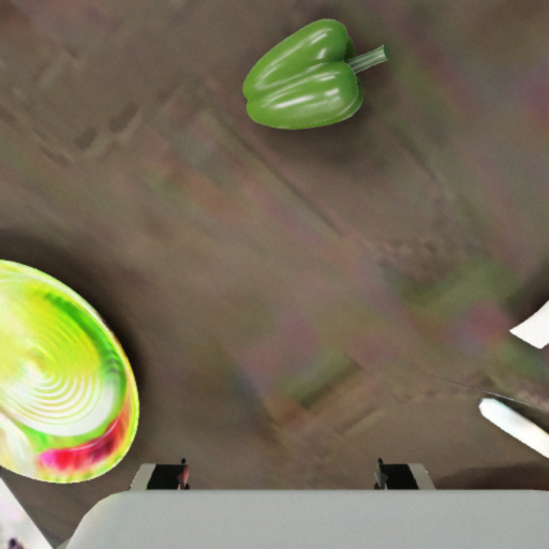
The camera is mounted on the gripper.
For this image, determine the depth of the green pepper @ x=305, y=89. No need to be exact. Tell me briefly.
The depth is 18 cm.
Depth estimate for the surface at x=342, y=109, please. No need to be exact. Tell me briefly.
I'd say 18 cm.
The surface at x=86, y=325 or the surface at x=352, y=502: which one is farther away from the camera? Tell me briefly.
My answer is the surface at x=86, y=325.
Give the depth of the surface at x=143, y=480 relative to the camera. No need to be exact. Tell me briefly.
Looks like 12 cm.
